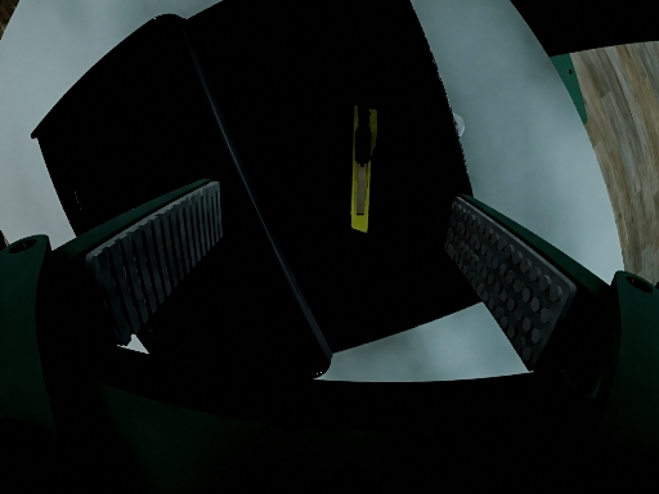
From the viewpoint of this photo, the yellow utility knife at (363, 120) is 0.19 meters away.
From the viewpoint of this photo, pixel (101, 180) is 0.16 meters away.
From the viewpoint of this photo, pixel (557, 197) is 0.22 meters away.
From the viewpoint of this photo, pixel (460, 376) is 0.30 meters away.
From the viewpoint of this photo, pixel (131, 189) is 0.16 meters away.
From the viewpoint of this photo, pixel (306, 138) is 0.20 meters away.
